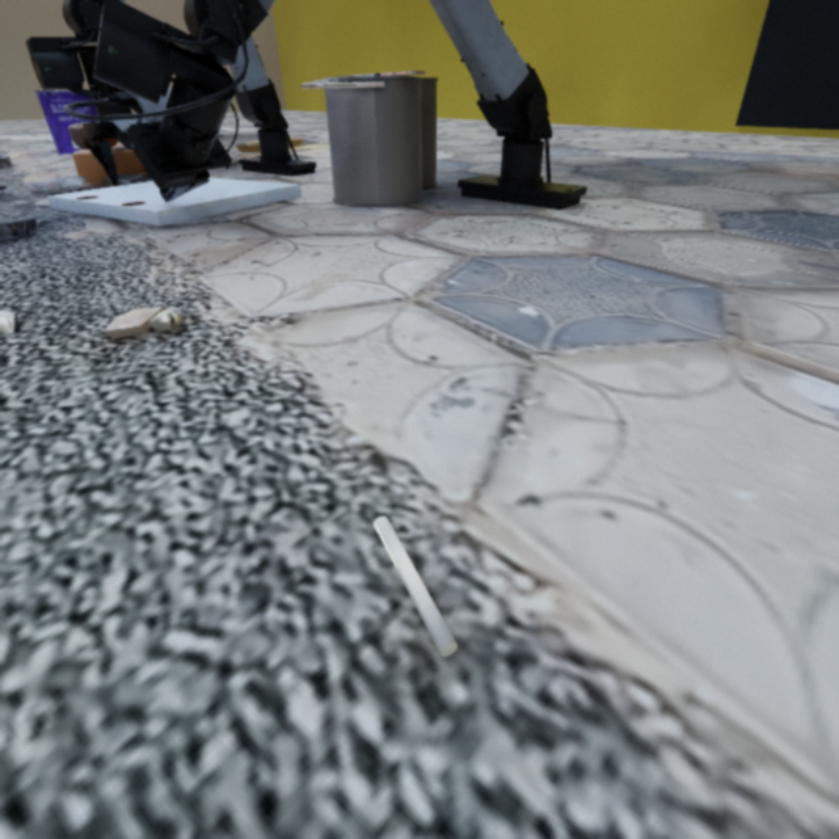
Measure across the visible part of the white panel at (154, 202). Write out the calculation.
Actual size ≈ 38.4 cm
Opposite edges: (51, 207), (296, 197)
Size in the image = √((296 − 51)² + (207 − 197)²) = 245 px
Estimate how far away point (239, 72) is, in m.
1.030
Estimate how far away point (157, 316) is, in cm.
38.9
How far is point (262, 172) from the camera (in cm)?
116.1
